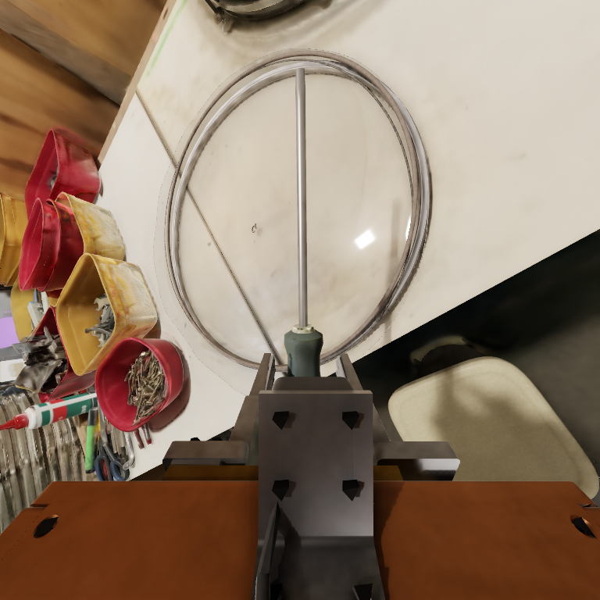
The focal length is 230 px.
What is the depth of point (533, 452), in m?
0.459
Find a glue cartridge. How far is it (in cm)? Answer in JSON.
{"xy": [54, 412], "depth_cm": 50.6}
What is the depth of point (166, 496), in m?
0.063
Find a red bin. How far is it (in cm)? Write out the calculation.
Pixel: (112, 408)
Opposite edges: (112, 347), (162, 410)
Size in pixels = sqrt((162 - 112)^2 + (410 - 347)^2) = 80 px
Physical size: about 14.4 cm
Distance from the camera = focal length * physical size / size in pixels = 230 * 14.4 / 80 = 41.4 cm
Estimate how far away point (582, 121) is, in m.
0.175
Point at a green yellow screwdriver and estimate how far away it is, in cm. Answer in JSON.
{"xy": [305, 341], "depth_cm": 13.7}
